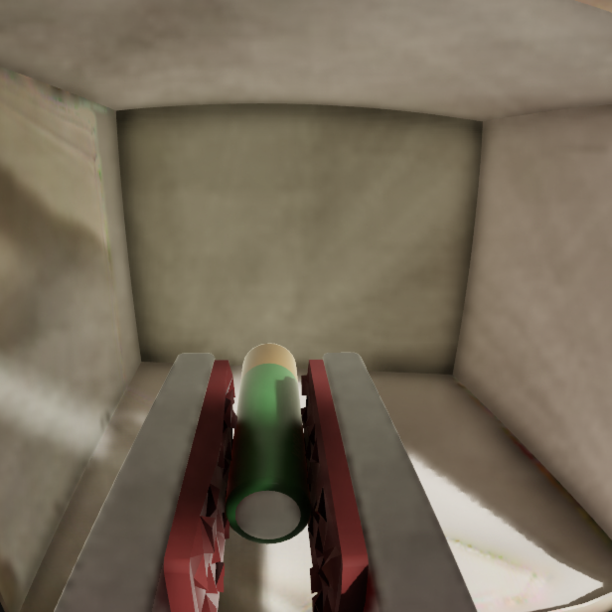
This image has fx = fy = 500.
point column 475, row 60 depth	7.1 centimetres.
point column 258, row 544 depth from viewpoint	8.1 centimetres.
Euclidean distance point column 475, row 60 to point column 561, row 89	2.1 centimetres.
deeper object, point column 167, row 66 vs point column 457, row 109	Point column 457, row 109.
